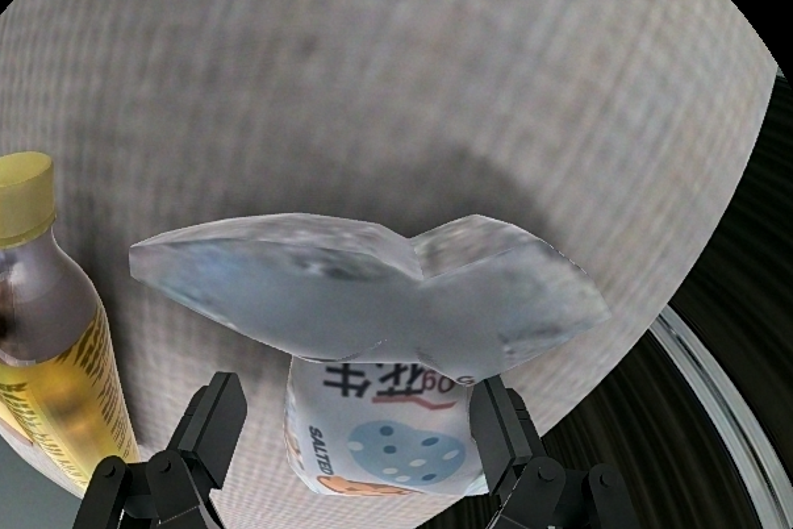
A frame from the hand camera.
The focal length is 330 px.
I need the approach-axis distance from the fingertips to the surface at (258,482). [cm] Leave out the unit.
1.7
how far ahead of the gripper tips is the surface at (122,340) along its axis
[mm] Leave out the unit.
7
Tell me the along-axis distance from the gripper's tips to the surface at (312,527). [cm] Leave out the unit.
2.5
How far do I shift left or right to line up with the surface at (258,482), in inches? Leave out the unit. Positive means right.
-2.8
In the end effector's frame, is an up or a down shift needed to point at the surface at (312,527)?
down
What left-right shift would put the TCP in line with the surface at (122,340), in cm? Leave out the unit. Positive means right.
-10.8
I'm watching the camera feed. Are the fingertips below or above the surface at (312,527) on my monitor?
above
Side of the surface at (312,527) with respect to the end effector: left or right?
left
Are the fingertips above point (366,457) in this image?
yes
